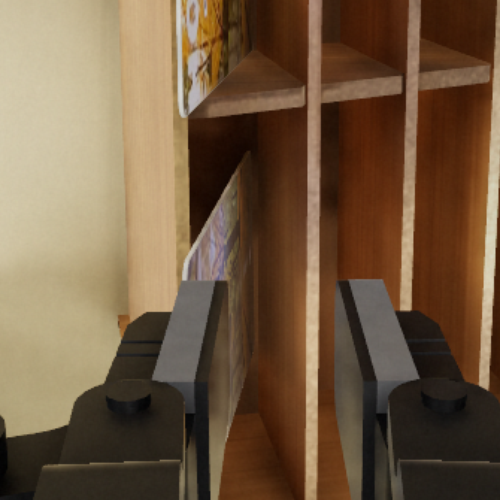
I need to move sideways to line up with the card at (x=211, y=2), and the move is 1.3cm left.
I need to move sideways to line up with the point at (x=175, y=206), and the move is 1.9cm left.
I need to move sideways to line up with the point at (x=33, y=111), and the move is 7.6cm left.
The vertical component of the card at (x=211, y=2)'s offset from the gripper axis, in the wrist image, is 4.7cm up.
The forward offset of the card at (x=211, y=2) from the gripper's fingertips along the approach axis is 5.7cm.
The gripper's vertical error to the point at (x=175, y=206), expressed in its own frame, is 1.1cm up.
The point at (x=175, y=206) lies ahead of the gripper tips, along the gripper axis, by 4.0cm.
According to the wrist camera, the point at (x=33, y=111) sits relative to the claw's center line at 0.2cm up.
